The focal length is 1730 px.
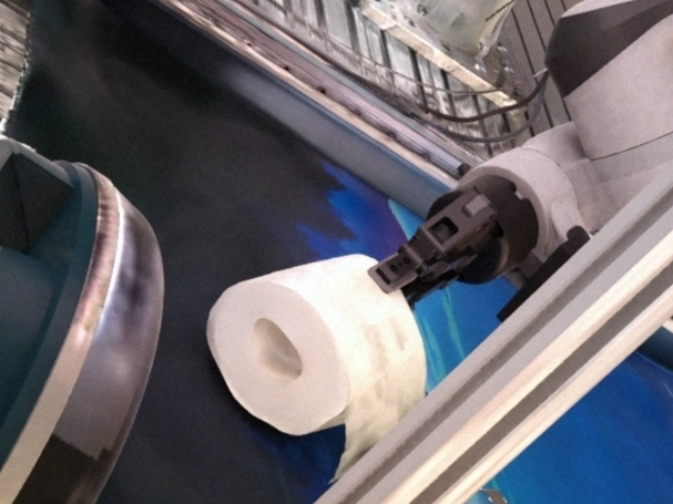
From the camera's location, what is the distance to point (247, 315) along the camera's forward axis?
1.15 meters

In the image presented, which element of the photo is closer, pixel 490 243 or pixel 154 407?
pixel 154 407

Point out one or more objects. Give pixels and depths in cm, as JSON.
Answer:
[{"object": "white toilet paper", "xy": [281, 368], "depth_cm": 115.8}]

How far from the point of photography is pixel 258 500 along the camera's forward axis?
3.639ft

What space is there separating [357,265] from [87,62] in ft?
1.00

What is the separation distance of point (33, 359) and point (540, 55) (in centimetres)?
135.8

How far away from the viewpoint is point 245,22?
144.5 centimetres

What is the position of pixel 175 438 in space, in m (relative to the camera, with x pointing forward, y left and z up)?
(1.095, 0.102, -0.118)

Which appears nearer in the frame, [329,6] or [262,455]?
[262,455]

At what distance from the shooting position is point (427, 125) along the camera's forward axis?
154.7cm

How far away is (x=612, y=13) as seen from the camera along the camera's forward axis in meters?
1.29

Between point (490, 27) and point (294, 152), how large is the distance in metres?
0.32

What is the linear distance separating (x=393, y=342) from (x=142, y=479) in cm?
21.5

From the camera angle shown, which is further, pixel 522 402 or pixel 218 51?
pixel 218 51

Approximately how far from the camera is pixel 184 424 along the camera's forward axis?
1.11 meters

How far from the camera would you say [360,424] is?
1133 mm

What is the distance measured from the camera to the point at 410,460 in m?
0.67

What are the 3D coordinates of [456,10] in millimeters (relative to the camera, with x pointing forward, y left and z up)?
(1682, -116, 234)
